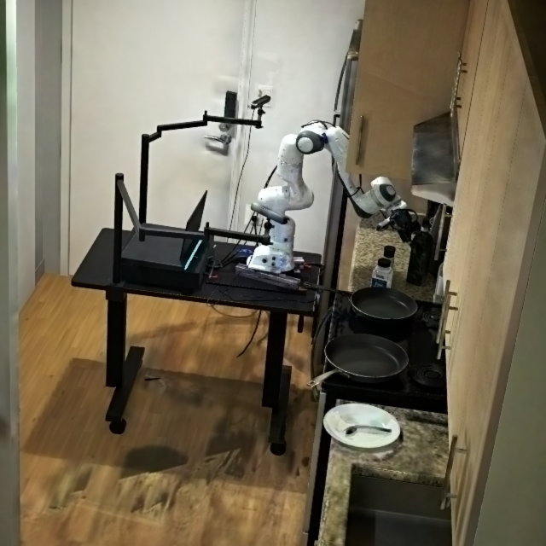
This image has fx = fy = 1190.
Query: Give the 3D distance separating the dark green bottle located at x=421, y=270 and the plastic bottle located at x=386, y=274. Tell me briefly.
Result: Approximately 0.23 meters.
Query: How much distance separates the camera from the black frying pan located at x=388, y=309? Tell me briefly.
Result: About 4.91 meters from the camera.
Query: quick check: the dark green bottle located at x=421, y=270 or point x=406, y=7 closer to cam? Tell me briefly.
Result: Should be point x=406, y=7.
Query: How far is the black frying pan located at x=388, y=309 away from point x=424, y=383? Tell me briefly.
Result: About 0.56 meters apart.
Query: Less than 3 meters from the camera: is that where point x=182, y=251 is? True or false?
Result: false
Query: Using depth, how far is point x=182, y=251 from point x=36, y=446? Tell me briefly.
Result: Straight line: 1.17 meters.
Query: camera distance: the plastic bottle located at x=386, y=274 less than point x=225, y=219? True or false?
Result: true
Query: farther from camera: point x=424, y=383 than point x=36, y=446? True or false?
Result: false
